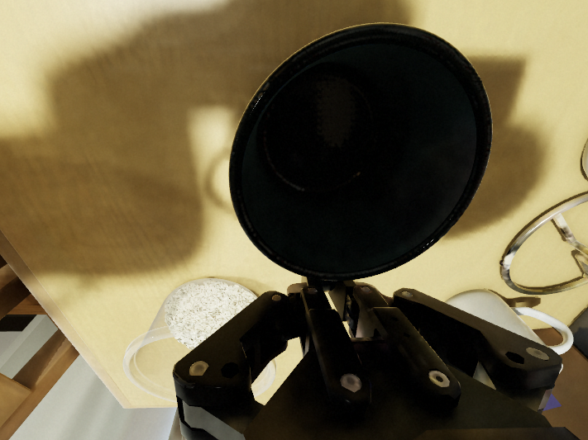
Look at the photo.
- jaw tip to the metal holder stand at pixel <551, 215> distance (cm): 22.6
